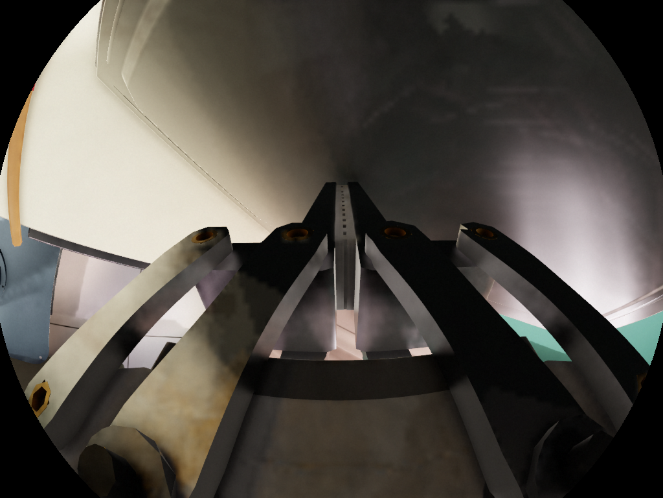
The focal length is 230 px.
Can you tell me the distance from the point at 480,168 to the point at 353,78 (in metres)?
0.04

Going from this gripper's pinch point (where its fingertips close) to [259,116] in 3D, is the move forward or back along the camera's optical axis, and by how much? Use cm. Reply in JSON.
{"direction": "back", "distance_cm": 1.9}

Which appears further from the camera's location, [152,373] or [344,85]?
[344,85]

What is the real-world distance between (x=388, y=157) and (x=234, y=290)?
0.07m

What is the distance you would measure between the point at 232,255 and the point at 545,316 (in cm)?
5.7

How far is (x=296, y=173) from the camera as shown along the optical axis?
0.387ft

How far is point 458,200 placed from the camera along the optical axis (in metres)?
0.08

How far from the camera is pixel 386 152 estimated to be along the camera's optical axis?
0.240ft

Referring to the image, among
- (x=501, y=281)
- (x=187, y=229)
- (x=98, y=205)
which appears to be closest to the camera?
(x=501, y=281)

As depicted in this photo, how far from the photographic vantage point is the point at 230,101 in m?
0.08

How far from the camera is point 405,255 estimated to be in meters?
0.04

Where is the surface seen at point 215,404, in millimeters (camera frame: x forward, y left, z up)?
(15, 10, -13)

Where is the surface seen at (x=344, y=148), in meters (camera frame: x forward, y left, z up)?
(0.082, -0.005, 0.038)

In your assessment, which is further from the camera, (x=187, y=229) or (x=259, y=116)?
(x=187, y=229)

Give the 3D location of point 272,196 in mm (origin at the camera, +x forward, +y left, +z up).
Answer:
(169, 44, 39)

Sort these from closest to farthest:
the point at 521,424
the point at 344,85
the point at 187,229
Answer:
the point at 521,424 < the point at 344,85 < the point at 187,229

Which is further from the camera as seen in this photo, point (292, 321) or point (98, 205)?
point (98, 205)

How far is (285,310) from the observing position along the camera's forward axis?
28mm

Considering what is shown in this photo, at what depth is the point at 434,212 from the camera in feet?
0.30

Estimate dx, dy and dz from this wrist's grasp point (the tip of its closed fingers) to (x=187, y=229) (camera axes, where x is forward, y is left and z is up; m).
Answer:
(0.132, 0.171, 0.004)

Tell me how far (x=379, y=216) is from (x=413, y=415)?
0.05 metres

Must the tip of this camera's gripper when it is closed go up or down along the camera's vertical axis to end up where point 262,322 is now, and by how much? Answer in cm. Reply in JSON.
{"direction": "down", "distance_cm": 2.6}

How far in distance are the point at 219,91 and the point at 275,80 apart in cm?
3.4

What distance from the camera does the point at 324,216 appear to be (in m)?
0.06

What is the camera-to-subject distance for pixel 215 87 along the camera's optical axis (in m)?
0.07

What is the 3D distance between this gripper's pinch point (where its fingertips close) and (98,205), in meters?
0.23
